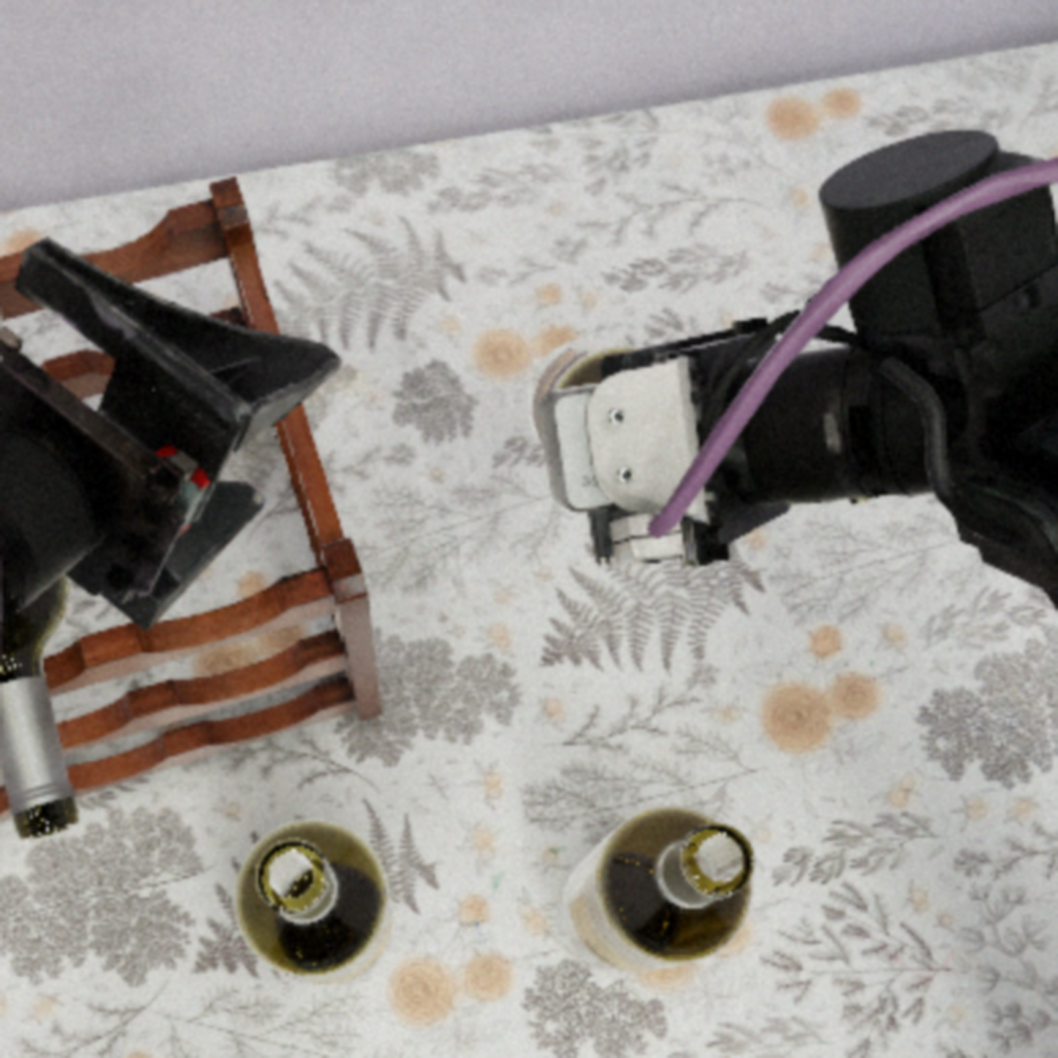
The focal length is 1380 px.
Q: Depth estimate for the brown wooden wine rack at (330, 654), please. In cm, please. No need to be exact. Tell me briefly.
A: Roughly 74cm.
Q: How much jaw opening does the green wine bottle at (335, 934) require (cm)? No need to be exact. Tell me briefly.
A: 7cm, roughly.
